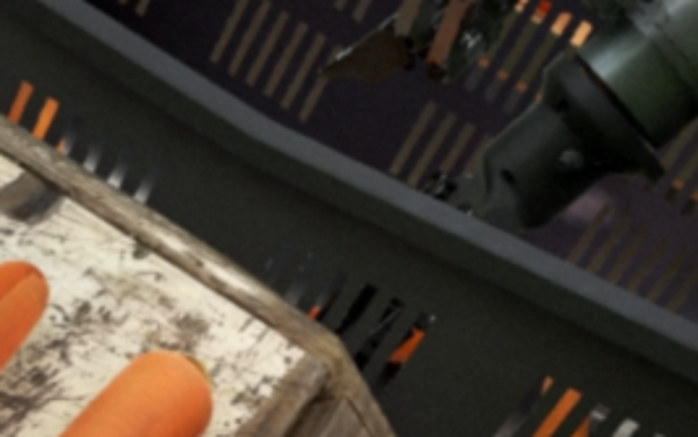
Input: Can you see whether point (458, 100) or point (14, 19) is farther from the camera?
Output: Point (458, 100).
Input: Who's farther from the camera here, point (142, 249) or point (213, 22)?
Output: Point (213, 22).
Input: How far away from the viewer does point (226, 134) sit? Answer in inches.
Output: Roughly 29.1 inches.
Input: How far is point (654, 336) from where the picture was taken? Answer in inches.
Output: Roughly 28.1 inches.
